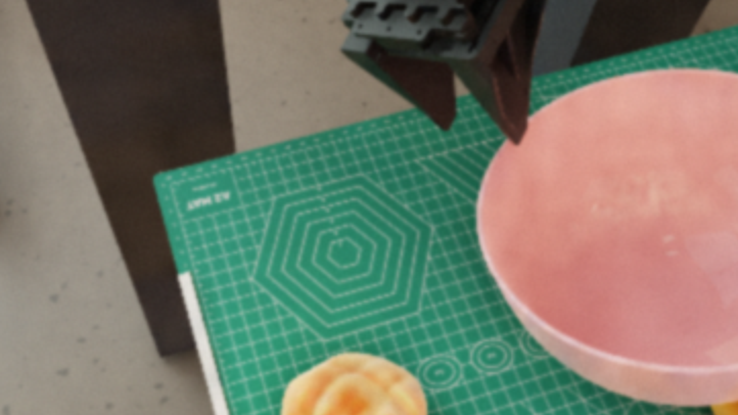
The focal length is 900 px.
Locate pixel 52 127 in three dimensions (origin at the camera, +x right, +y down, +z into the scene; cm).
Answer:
(-52.0, -13.1, 145.4)

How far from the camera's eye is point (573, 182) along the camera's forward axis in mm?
558

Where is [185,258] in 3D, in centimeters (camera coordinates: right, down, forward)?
(-11.3, 3.1, 54.7)

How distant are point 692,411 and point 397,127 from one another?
0.251 metres

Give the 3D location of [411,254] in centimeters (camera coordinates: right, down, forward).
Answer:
(2.6, 2.9, 55.9)

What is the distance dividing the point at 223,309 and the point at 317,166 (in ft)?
0.379

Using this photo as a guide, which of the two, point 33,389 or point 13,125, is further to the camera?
point 13,125

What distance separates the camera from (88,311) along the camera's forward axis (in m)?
1.300

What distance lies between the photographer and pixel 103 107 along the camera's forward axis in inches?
30.20

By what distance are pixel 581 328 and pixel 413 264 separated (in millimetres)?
105

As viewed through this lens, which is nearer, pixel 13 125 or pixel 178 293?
pixel 178 293

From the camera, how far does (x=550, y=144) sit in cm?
54.1

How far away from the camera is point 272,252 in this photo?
0.553 m

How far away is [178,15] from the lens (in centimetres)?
70.2

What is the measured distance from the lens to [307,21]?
1.602 metres

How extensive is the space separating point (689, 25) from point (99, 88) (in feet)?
2.000

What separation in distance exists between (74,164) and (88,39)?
774mm

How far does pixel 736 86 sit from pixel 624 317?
0.477 ft

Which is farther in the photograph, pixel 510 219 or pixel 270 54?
pixel 270 54

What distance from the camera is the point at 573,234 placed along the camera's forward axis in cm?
55.8

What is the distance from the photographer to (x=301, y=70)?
154.5cm

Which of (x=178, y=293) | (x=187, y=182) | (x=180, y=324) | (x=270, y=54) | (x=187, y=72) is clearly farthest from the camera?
(x=270, y=54)

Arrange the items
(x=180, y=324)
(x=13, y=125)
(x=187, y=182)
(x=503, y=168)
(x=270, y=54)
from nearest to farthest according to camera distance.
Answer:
(x=503, y=168) < (x=187, y=182) < (x=180, y=324) < (x=13, y=125) < (x=270, y=54)
